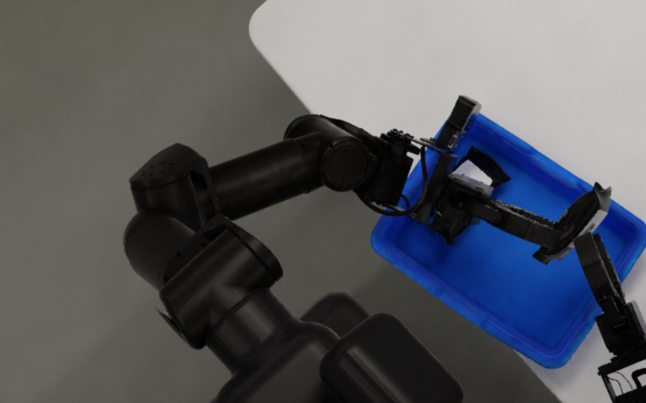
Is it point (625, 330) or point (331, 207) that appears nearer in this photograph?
point (625, 330)

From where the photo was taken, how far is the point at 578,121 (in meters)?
4.77

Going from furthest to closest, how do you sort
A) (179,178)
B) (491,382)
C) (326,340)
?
(491,382)
(179,178)
(326,340)

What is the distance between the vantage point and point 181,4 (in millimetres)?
5620

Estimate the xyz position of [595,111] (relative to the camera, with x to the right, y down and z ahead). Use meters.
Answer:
(0.375, -0.124, 4.771)

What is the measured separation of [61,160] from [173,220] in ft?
4.46

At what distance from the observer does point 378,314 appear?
3.97m

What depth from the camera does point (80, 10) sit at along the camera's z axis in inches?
221.74

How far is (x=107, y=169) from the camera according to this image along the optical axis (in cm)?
559.6

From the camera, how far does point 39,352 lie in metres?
5.57

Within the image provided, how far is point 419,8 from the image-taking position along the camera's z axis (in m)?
4.81

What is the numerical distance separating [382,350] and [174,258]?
0.33 metres

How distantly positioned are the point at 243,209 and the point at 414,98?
0.46 m

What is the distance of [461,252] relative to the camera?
4.76 meters

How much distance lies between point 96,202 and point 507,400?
73.6 cm

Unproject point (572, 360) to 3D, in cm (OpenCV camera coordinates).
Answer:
(34.2, 21.8, 473.2)

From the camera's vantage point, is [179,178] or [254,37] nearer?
[179,178]
